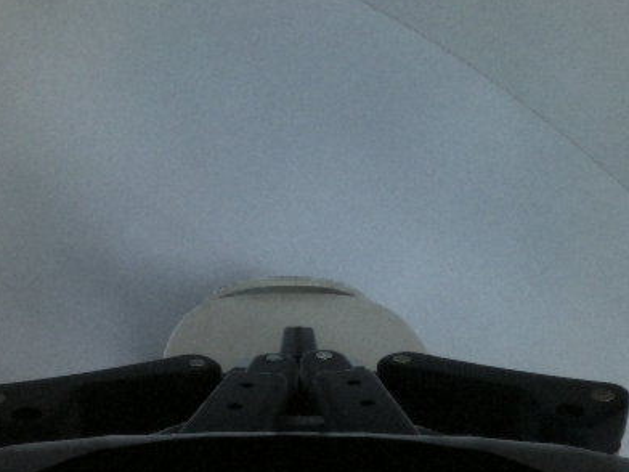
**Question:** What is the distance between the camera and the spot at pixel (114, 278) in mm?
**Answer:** 352 millimetres

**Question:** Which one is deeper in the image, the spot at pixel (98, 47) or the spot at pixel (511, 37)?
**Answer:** the spot at pixel (511, 37)

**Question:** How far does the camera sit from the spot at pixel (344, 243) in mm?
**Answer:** 381 millimetres

